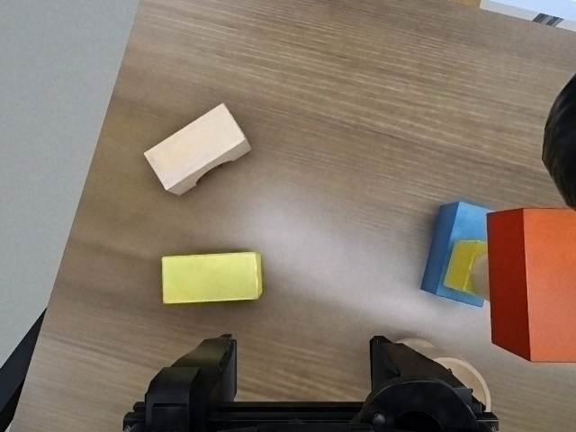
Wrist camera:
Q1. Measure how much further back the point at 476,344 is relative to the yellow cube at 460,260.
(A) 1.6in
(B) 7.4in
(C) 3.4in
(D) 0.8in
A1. (A) 1.6in

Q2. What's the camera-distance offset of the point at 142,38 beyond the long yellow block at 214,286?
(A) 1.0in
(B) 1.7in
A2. (B) 1.7in

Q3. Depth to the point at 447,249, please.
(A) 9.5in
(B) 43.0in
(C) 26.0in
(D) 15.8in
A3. (A) 9.5in

